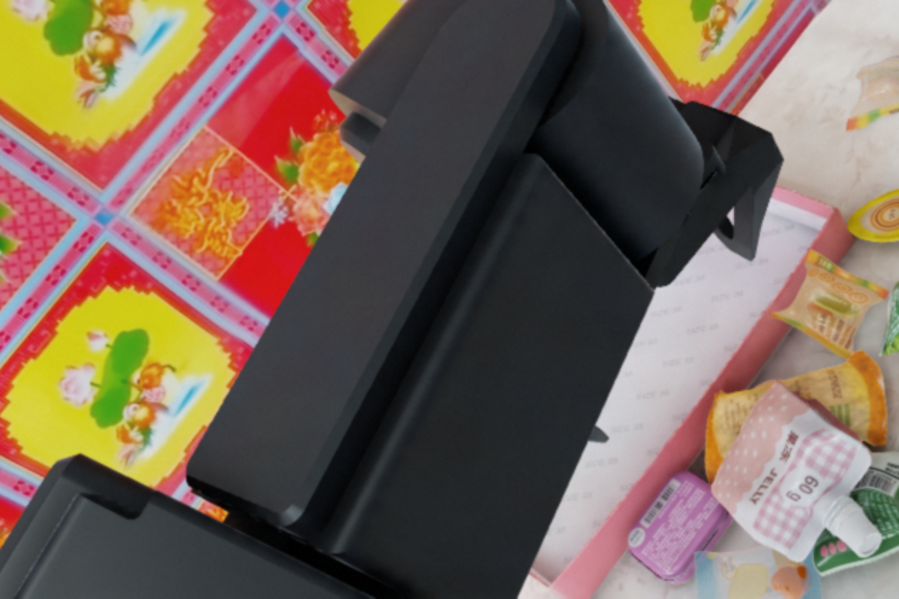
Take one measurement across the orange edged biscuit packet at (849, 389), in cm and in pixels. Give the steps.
True size ≈ 3.7 cm
Edges: (833, 414), (871, 358)
Apparent size = √((871 - 833)² + (414 - 358)²) = 68 px
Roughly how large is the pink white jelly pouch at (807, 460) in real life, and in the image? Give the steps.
True size ≈ 7.8 cm
Edges: (747, 531), (841, 421)
Apparent size = √((841 - 747)² + (531 - 421)²) = 145 px
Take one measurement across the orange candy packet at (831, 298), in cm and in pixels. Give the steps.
True size ≈ 4.6 cm
Edges: (810, 337), (847, 271)
Apparent size = √((847 - 810)² + (337 - 271)²) = 76 px
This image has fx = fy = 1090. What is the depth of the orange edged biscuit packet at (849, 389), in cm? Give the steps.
Distance = focal length × true size / apparent size = 1090 × 3.7 / 68 = 59.3 cm
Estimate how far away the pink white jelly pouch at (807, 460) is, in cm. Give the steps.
Distance = focal length × true size / apparent size = 1090 × 7.8 / 145 = 58.6 cm
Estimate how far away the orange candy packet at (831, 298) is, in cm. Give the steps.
Distance = focal length × true size / apparent size = 1090 × 4.6 / 76 = 66.0 cm
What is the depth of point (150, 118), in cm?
58.7
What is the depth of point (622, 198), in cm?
28.3
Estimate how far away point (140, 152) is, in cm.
58.9
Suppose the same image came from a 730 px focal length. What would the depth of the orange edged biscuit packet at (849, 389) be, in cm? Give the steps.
Distance = focal length × true size / apparent size = 730 × 3.7 / 68 = 39.7 cm
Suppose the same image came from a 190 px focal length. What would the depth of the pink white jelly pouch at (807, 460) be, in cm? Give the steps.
Distance = focal length × true size / apparent size = 190 × 7.8 / 145 = 10.2 cm
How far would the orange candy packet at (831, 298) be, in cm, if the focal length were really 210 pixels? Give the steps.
Distance = focal length × true size / apparent size = 210 × 4.6 / 76 = 12.7 cm
